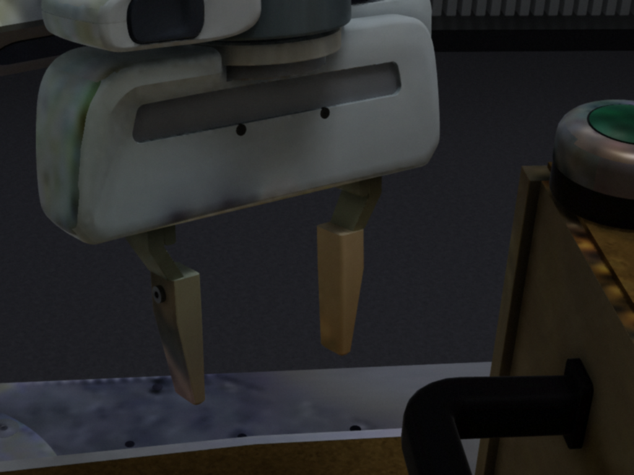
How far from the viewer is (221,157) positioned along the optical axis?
538 millimetres

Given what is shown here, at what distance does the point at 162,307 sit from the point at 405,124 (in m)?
0.14

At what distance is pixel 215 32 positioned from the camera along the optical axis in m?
0.50

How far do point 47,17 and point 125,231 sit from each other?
0.09 meters

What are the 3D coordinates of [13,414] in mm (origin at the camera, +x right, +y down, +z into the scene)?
(-265, 154, 1092)

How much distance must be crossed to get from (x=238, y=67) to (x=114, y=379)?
663 millimetres

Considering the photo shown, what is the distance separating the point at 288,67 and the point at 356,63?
0.05m

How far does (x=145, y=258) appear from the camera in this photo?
0.55 metres

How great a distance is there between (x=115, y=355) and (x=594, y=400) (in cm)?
205.1

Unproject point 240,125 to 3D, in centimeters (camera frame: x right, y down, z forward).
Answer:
(-3.3, -4.8, 54.0)

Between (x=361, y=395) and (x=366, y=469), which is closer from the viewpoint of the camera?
(x=366, y=469)

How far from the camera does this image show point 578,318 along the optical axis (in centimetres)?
57.3

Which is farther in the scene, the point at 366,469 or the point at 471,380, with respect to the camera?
the point at 366,469

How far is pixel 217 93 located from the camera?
53.1 centimetres

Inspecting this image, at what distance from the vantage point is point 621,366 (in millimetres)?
520

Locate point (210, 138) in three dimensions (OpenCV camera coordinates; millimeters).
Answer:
(-45, -42, 532)

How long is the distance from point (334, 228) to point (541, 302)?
112 millimetres

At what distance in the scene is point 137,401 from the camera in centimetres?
111.4

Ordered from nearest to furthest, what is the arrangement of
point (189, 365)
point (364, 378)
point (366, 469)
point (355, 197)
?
1. point (189, 365)
2. point (355, 197)
3. point (366, 469)
4. point (364, 378)

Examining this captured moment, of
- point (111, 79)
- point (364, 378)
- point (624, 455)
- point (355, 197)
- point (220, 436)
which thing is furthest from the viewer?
point (364, 378)

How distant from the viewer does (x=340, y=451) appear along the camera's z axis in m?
0.76

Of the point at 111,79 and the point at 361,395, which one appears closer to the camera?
the point at 111,79

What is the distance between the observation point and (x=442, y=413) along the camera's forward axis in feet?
1.79
